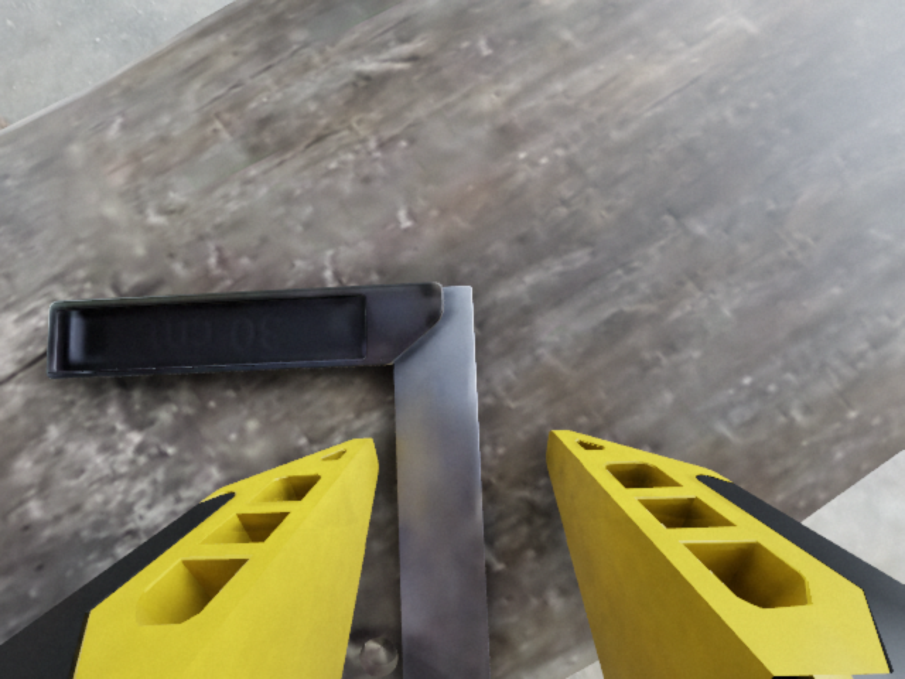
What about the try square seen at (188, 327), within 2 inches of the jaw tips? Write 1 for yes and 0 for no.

0

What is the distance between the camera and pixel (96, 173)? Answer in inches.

4.5 inches

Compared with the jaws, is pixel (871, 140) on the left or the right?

right

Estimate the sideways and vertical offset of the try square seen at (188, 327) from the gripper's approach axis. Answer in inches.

left by 3.4 inches, up by 1.3 inches

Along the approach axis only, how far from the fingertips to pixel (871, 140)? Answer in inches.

2.3 inches

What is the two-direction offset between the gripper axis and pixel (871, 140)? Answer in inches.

right by 5.8 inches, up by 3.4 inches

